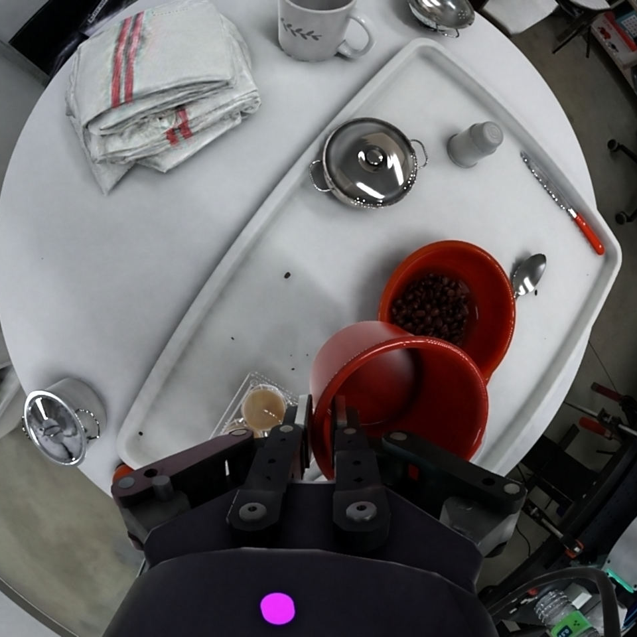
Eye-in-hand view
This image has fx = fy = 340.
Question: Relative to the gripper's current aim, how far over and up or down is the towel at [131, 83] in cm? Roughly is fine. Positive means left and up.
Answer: [19, 26]

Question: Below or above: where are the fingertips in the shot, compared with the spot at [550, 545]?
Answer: above

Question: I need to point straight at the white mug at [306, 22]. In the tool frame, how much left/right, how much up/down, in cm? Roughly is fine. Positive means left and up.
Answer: [2, 33]

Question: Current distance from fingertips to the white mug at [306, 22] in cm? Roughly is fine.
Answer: 35

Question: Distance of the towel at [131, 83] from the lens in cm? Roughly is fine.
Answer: 22

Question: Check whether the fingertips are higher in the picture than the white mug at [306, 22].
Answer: no

